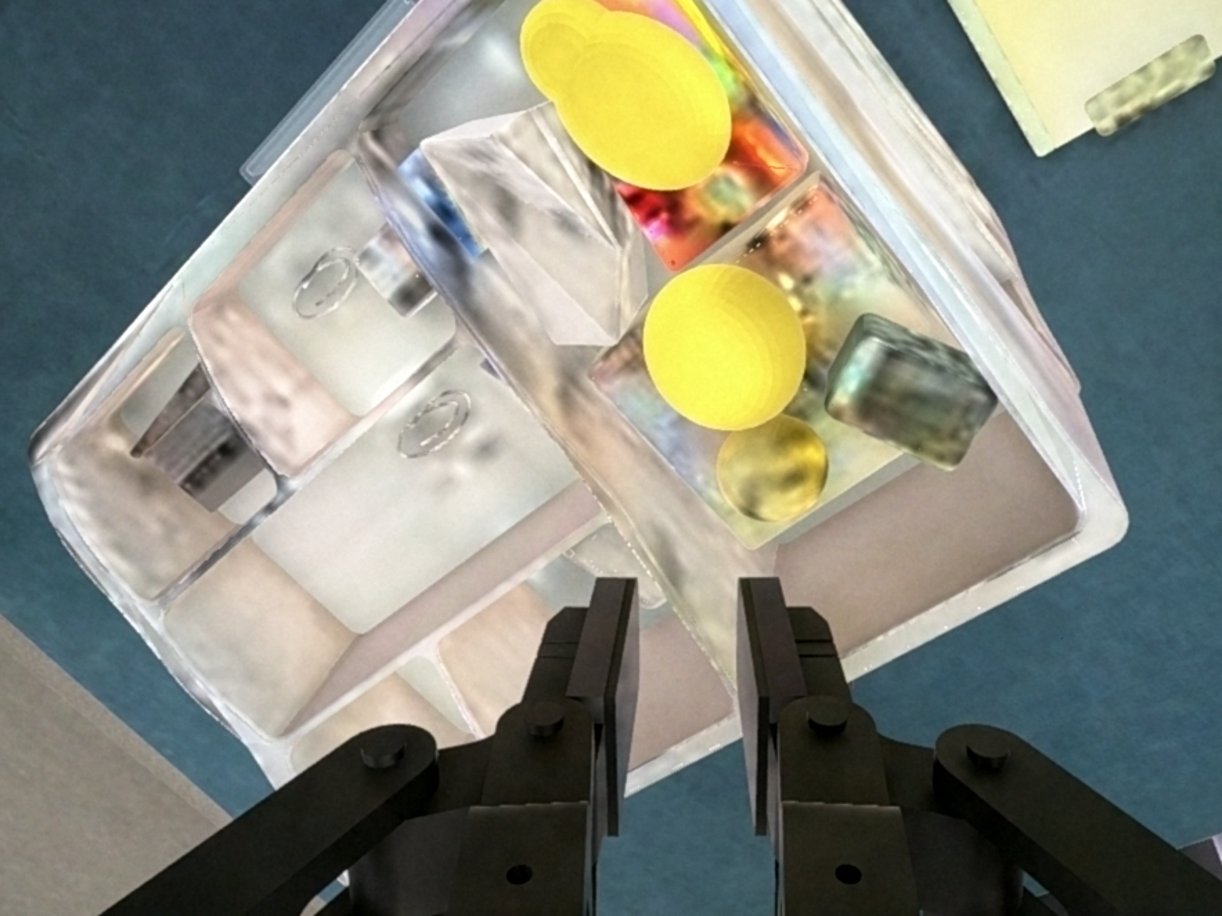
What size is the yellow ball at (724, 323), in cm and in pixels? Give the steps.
Real span ≈ 3.2 cm
Edge pixels: (724, 264), (724, 430)
Span in pixels = 430 - 264 = 166 px
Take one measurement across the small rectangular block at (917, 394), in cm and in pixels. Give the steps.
Real span ≈ 3.2 cm
Edge pixels: (837, 355), (983, 426)
Span in pixels = √((983 - 837)² + (426 - 355)²) = 162 px
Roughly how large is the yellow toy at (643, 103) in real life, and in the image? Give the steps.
Real span ≈ 4.2 cm
Edge pixels: (541, 1), (712, 172)
Span in pixels = √((712 - 541)² + (172 - 1)²) = 242 px
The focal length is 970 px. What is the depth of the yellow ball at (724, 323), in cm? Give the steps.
Depth = focal length · real span / span in pixels = 970 · 3.2 / 166 = 18.7 cm
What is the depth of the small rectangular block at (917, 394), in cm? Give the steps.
Depth = focal length · real span / span in pixels = 970 · 3.2 / 162 = 19.2 cm
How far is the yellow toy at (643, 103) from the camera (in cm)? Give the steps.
Depth = focal length · real span / span in pixels = 970 · 4.2 / 242 = 16.8 cm
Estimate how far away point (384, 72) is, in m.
0.197
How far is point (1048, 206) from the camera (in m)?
0.385
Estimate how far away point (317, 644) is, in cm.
27.5
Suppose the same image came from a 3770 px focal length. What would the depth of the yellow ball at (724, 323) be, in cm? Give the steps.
Depth = focal length · real span / span in pixels = 3770 · 3.2 / 166 = 72.7 cm
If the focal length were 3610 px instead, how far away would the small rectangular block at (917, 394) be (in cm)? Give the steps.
Depth = focal length · real span / span in pixels = 3610 · 3.2 / 162 = 71.3 cm
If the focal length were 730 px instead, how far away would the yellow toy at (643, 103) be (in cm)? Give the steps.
Depth = focal length · real span / span in pixels = 730 · 4.2 / 242 = 12.7 cm
